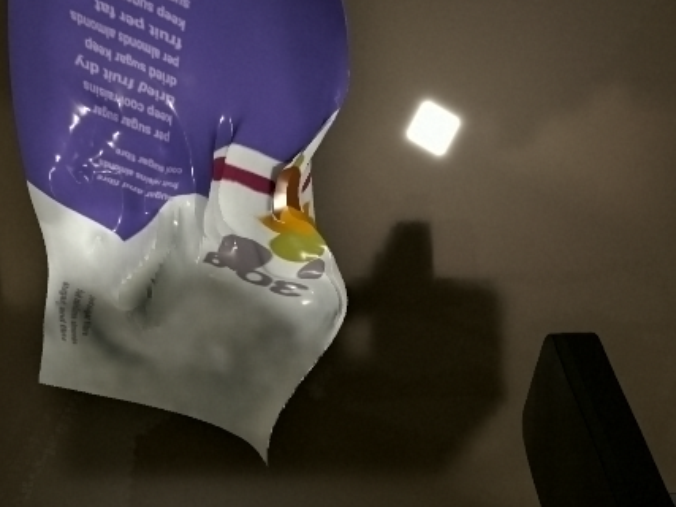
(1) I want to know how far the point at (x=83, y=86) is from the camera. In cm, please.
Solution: 14.9 centimeters
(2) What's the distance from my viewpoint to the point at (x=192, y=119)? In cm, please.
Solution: 15.7 centimeters
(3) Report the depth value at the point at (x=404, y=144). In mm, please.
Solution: 183 millimeters
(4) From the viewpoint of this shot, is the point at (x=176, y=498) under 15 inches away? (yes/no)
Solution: yes
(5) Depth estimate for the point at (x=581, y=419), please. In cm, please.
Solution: 11.3 centimeters
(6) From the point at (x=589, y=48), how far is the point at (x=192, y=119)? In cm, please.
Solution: 8.7 centimeters
